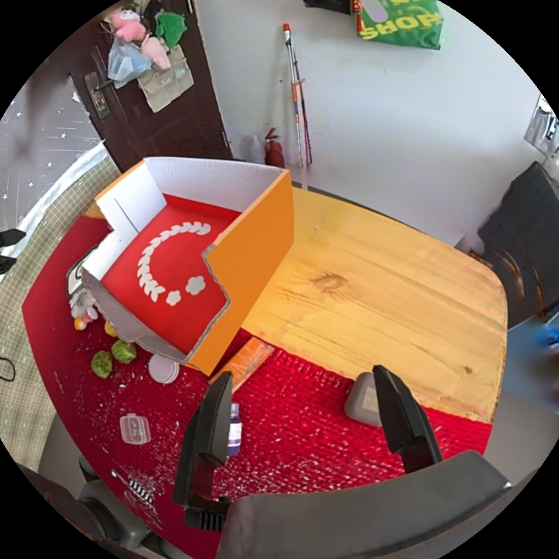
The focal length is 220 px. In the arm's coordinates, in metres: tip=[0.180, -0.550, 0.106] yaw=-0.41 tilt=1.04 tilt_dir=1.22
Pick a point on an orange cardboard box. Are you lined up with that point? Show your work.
Orange cardboard box: pixel (206, 226)
Spot straight below the gripper: (304, 383)
Offset right in the image ≈ -0.148 m
Offset up in the image ≈ 0.235 m
Image right, in the arm's axes = (cos(yaw), sin(yaw)) = (cos(-0.41), sin(-0.41)) = (0.917, -0.399)
Image up, in the arm's axes = (-sin(yaw), cos(yaw)) = (0.399, 0.917)
Move = offset right * image right + offset up * image up = -0.148 * (0.917, -0.399) + 0.235 * (0.399, 0.917) = (-0.042, 0.275) m
New position = tip + move = (0.180, -0.550) + (-0.042, 0.275) = (0.138, -0.275) m
Length of the move = sqrt((-0.042)^2 + 0.275^2) = 0.278 m
Lined up (within 0.02 m)? 0.278 >= 0.02, so no
